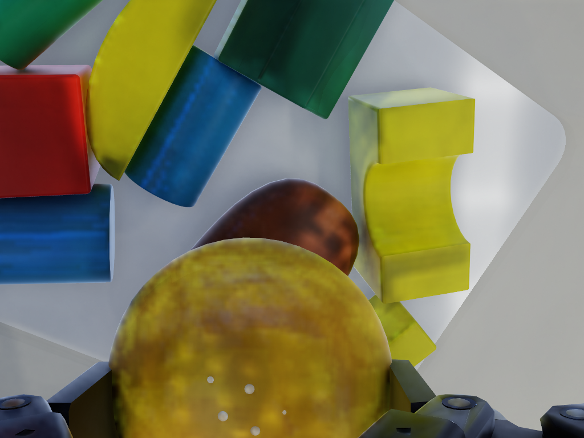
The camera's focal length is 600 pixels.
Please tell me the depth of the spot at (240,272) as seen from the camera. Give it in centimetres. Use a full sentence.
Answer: Along the camera's viewing axis, the spot at (240,272) is 13.6 cm out.
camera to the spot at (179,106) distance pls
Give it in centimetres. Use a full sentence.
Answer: The spot at (179,106) lies at roughly 16.2 cm from the camera.
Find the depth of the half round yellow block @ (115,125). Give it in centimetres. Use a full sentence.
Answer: Looking through the camera, the half round yellow block @ (115,125) is about 15.5 cm away.
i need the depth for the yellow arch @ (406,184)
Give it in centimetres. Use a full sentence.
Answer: Relative to the camera, the yellow arch @ (406,184) sits at a depth of 19.0 cm.
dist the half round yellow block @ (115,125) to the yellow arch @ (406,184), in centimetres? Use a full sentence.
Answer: Going straight from the half round yellow block @ (115,125) to the yellow arch @ (406,184) covers 9.0 cm.
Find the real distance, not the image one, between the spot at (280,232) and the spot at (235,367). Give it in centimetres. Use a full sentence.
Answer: The distance from the spot at (280,232) to the spot at (235,367) is 5.6 cm.
